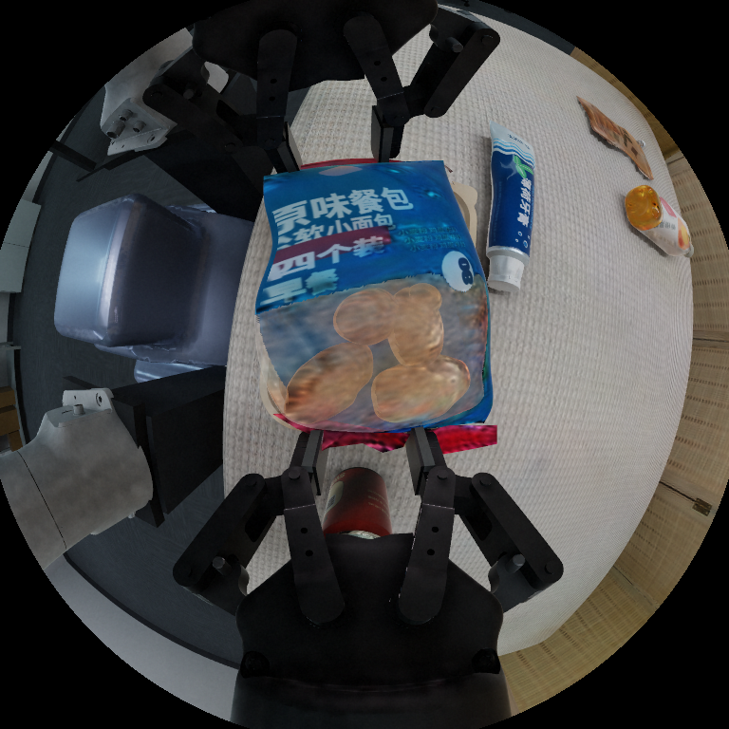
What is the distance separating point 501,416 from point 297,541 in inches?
8.37

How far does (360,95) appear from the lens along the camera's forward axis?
0.185 metres

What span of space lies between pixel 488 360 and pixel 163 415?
334 millimetres

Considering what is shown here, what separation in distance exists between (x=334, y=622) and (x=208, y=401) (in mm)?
387

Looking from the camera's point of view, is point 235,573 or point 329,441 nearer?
point 235,573

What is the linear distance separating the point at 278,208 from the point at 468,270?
10.0 cm

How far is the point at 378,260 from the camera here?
0.108 metres

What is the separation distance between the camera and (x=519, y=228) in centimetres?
16.5

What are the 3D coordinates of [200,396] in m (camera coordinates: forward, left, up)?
(0.339, 0.244, -0.047)

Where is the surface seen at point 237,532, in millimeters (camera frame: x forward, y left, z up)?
(76, 47, -62)

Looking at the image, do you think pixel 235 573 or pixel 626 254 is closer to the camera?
pixel 235 573

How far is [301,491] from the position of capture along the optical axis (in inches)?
3.72

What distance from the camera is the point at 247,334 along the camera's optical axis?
21.3 centimetres

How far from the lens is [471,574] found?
0.242 m

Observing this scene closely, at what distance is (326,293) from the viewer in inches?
4.35

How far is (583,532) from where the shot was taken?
0.787 ft
